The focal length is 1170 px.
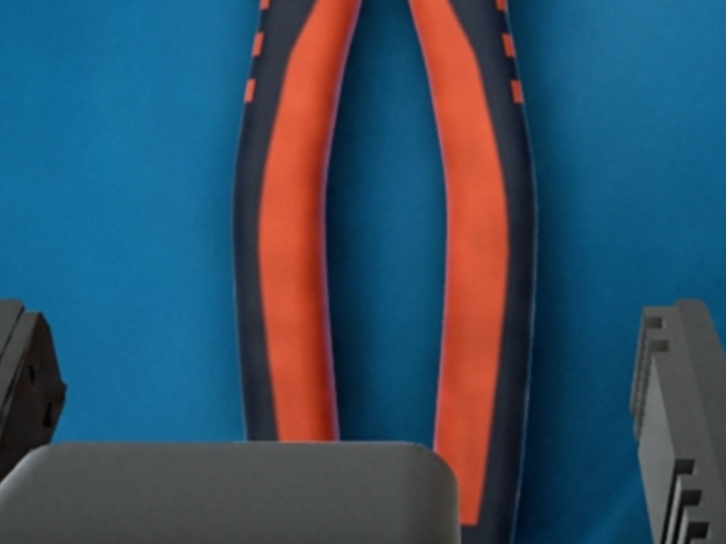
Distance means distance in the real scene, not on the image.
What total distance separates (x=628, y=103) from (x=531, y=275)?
0.122 ft

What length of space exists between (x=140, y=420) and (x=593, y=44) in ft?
0.331

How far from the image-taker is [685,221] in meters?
0.199

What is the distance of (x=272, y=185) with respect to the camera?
0.594 ft

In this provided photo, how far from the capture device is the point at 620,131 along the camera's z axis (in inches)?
7.75

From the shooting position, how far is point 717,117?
19.7 centimetres

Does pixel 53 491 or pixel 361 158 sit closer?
pixel 53 491

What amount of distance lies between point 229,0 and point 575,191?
0.066 metres

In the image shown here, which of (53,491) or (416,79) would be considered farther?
(416,79)

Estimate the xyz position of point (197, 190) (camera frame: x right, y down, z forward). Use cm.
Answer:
(-2.8, -1.4, 20.1)

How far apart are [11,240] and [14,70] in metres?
0.029

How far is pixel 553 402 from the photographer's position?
0.203 meters

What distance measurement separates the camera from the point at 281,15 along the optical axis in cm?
17.9

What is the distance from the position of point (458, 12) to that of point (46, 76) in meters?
0.072

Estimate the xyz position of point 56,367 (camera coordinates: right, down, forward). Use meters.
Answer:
(-0.037, 0.012, 0.144)

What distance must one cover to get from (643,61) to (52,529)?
16.2cm

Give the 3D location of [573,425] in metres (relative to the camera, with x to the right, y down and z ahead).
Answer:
(0.037, 0.027, 0.204)

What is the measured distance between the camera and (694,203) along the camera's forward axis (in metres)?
0.199

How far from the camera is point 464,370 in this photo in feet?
0.600

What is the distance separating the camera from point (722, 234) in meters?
0.200
